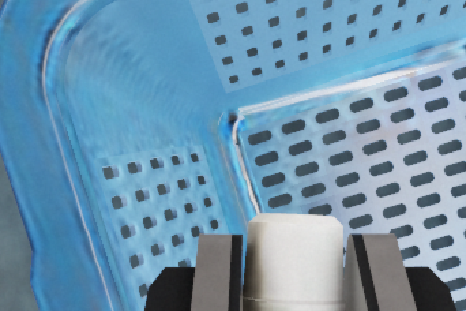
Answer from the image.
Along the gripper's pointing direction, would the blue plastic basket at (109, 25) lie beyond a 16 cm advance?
nope
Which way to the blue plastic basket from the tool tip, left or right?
left
